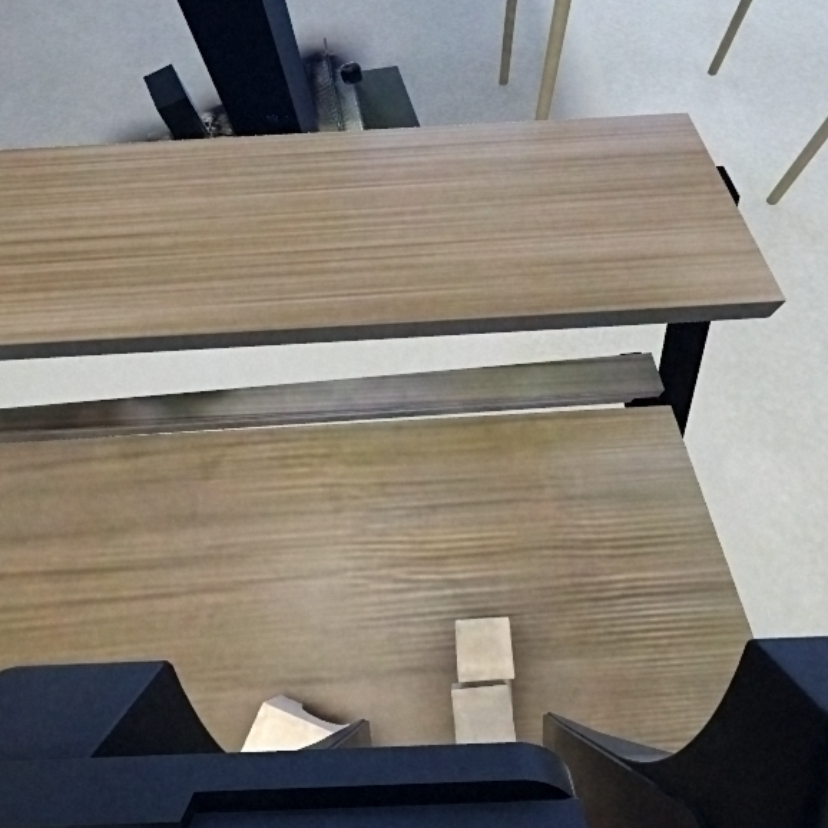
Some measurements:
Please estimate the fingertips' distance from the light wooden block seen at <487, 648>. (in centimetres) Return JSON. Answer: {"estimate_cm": 10.2}
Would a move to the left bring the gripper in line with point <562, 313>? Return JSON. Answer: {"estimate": false}
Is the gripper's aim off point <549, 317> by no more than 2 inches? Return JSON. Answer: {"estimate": false}
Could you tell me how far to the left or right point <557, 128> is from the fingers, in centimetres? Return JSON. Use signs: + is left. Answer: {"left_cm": -7.1}
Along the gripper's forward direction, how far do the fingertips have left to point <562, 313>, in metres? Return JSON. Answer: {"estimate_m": 0.130}
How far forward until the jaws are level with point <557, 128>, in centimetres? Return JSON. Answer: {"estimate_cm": 22.2}
